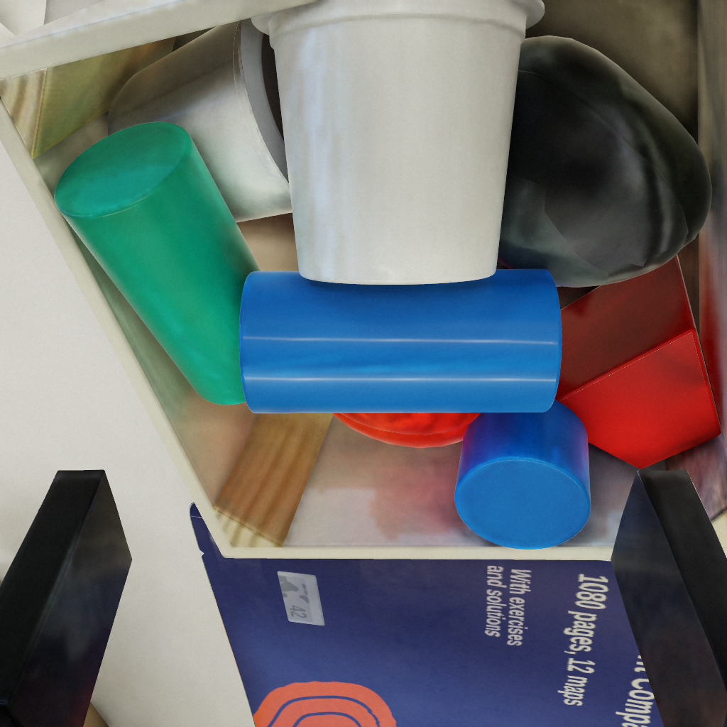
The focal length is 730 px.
Question: How far apart sideways are the gripper tips and the green cylinder located at [180, 281], and in what direction?
Answer: Left 37 millimeters

Question: teleop check: sideways distance from claw to point [706, 190]?
Answer: Right 65 millimeters

Question: Determine if the end effector, advanced 70 millimeters along its pointing direction, would still be short of the green cylinder located at [180, 281]. Reply YES or NO.
Answer: NO

Question: If the end effector travels 200 millimeters straight along where it's pointed, does it stop short of point [177, 550]? Reply YES or NO.
Answer: NO

Question: Tell me the sideways distance I'd have to cover to line up with the blue cylinder located at [505, 480].
Answer: Right 30 millimeters

Question: From where this photo was taken, how far away is the blue cylinder located at [505, 480]?
Answer: 157 millimeters

